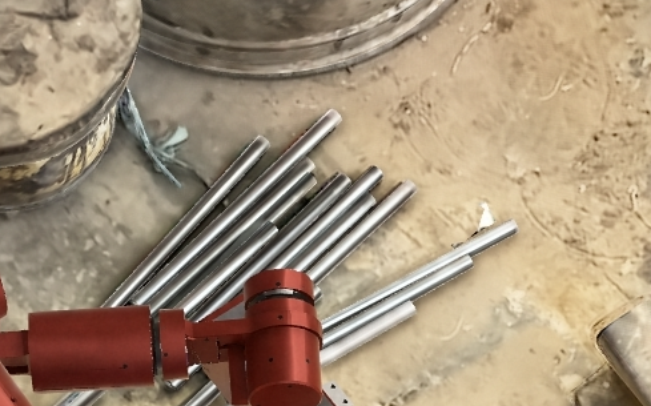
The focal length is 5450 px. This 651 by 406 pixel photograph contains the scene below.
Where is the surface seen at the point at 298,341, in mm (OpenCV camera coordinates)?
(-19, 99, 3905)

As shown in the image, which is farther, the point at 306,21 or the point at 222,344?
the point at 306,21

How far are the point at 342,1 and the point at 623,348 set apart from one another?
1.213 ft

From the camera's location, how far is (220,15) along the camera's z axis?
4.331 m

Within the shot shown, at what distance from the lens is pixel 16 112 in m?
4.168

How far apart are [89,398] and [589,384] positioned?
15.43 inches

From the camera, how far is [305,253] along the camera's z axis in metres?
4.325

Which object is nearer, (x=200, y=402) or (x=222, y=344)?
(x=222, y=344)

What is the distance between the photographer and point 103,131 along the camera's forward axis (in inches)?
171.16

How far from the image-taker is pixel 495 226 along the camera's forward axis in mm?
4340

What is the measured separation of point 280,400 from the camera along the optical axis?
12.818ft

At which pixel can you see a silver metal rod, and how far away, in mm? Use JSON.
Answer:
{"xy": [409, 308], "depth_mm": 4304}

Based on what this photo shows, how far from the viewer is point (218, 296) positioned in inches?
169.63

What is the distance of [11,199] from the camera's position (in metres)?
4.340

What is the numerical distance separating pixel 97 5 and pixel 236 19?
164mm

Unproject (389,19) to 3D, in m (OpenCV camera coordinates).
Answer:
(0.051, -0.148, 4.381)
